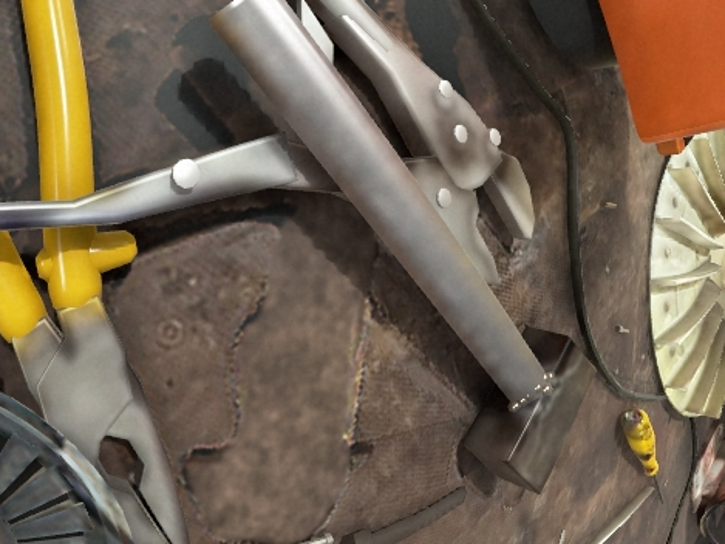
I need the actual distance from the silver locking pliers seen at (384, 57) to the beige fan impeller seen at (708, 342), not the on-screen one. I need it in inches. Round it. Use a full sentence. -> As the crow flies, the silver locking pliers seen at (384, 57) to the beige fan impeller seen at (708, 342) is 14 inches.
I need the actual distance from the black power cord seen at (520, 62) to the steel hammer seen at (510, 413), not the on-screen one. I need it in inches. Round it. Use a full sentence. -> As the crow flies, the black power cord seen at (520, 62) to the steel hammer seen at (510, 413) is 7 inches.
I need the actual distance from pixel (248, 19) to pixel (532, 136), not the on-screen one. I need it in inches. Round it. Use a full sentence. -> As the crow flies, pixel (248, 19) to pixel (532, 136) is 7 inches.
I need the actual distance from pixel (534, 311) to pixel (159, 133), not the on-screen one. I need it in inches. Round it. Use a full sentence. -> As the crow flies, pixel (534, 311) to pixel (159, 133) is 8 inches.
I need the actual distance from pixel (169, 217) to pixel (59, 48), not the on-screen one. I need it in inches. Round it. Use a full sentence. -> As the crow flies, pixel (169, 217) to pixel (59, 48) is 2 inches.
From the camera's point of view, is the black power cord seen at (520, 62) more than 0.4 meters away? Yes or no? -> No
